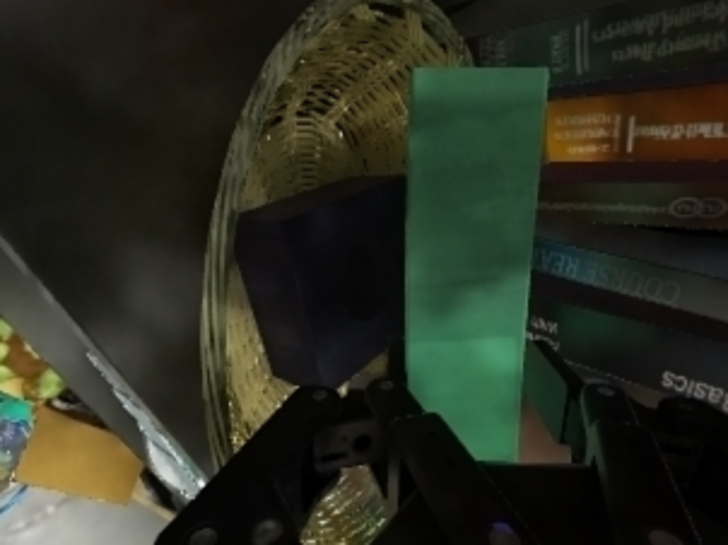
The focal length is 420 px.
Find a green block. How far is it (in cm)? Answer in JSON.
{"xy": [459, 312], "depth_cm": 12.7}
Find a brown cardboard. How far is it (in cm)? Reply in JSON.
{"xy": [85, 461], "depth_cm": 69.9}
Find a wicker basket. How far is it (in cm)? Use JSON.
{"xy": [247, 384], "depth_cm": 18.4}
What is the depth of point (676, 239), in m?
0.21
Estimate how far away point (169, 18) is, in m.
0.14
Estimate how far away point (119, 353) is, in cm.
14.7
